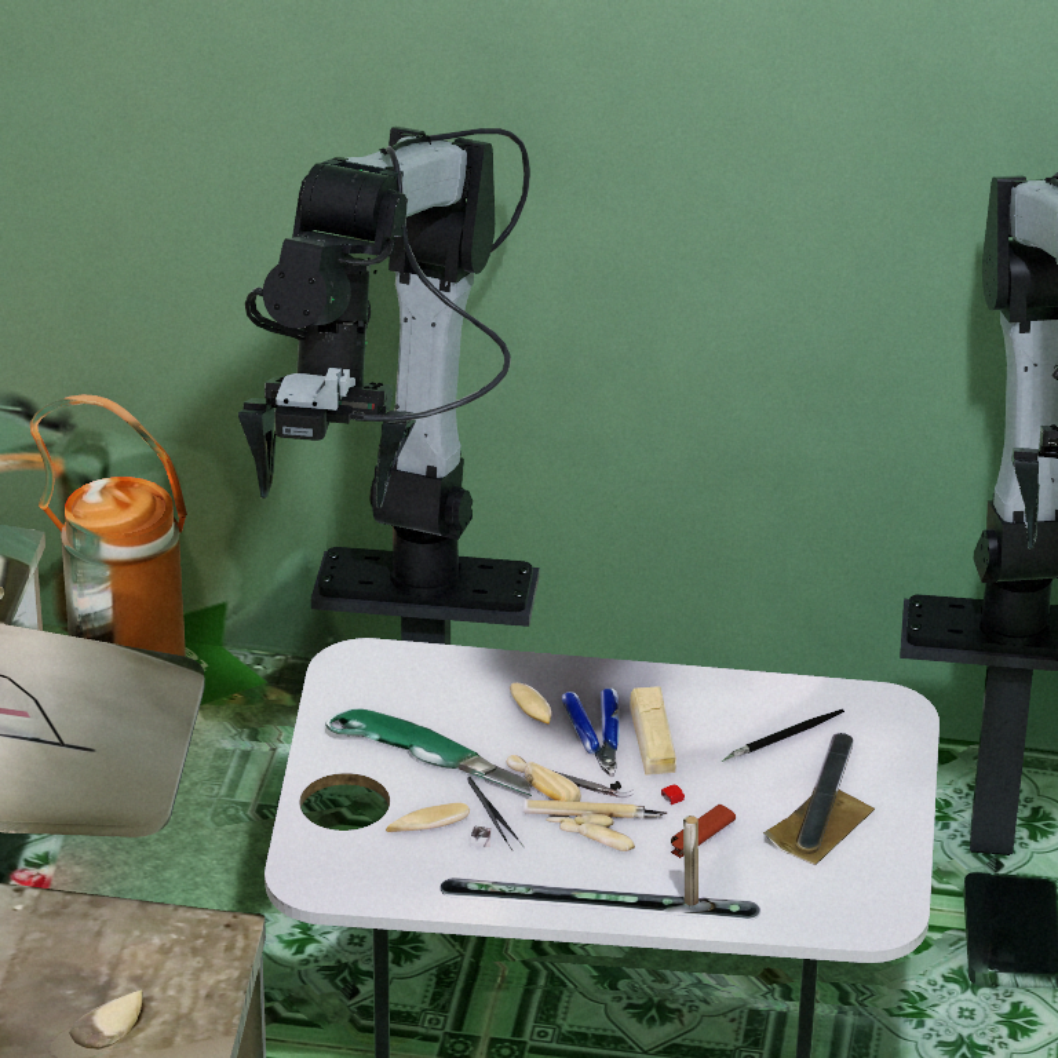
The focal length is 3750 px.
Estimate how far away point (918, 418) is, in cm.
361.1
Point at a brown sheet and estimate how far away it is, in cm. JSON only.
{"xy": [842, 814], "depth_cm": 331.8}
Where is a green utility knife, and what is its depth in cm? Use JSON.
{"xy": [411, 740], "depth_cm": 338.1}
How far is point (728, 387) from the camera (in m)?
3.63
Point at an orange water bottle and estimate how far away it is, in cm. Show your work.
Location: (149, 584)
Endpoints: (62, 533), (184, 519)
Size in pixels = √((184 − 62)² + (533 − 519)²) = 123 px
Physical size ≈ 12.1 cm
Depth = focal length × physical size ÷ size in pixels = 3750 × 12.1 ÷ 123 = 368.9 cm
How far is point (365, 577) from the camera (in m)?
3.58
